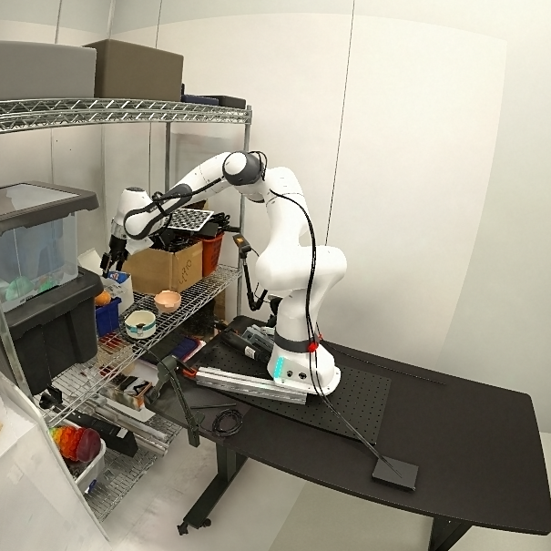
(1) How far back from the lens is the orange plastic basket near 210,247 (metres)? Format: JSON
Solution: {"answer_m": 1.77}
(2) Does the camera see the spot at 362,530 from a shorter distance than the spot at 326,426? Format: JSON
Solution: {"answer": false}
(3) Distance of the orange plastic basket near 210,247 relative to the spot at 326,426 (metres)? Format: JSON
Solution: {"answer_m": 1.12}
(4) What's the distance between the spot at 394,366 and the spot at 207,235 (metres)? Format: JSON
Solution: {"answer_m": 1.09}
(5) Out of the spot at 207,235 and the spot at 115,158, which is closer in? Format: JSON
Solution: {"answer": "spot at 207,235"}
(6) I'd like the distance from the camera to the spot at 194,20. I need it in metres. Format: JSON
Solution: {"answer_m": 1.60}
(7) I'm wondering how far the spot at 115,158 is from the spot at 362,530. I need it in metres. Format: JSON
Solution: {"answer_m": 2.52}
